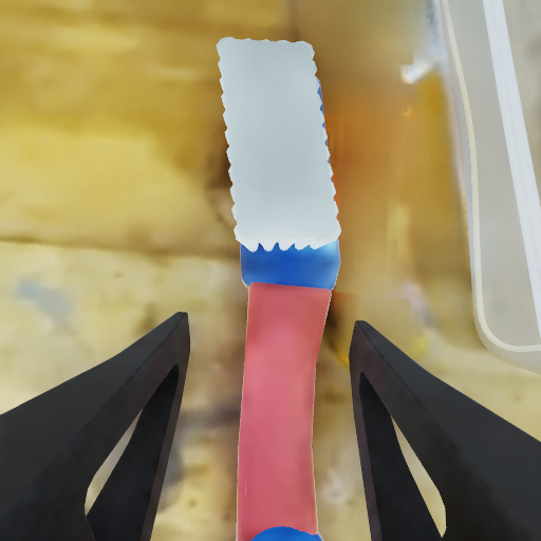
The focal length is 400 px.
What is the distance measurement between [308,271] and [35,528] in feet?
0.283

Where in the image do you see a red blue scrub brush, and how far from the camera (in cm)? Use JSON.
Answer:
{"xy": [298, 269], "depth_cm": 11.8}

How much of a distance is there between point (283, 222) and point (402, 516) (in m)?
0.072

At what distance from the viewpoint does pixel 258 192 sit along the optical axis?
101mm

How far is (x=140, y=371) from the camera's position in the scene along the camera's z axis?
0.077 metres

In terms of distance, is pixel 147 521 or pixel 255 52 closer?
pixel 147 521

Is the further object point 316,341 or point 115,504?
point 316,341

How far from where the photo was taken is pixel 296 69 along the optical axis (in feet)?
0.356

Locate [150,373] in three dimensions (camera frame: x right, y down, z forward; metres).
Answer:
(-0.025, 0.021, 0.083)

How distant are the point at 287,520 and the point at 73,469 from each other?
6.8 cm

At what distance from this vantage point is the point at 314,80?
0.355 ft

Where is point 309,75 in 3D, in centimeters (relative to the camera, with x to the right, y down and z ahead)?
(1.0, -5.3, 10.8)

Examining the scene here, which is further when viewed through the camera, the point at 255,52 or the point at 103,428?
the point at 255,52

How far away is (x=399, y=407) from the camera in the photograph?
0.077m

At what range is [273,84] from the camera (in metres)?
0.107

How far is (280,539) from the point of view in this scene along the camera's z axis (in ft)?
0.331

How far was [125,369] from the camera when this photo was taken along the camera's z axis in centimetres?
7.5
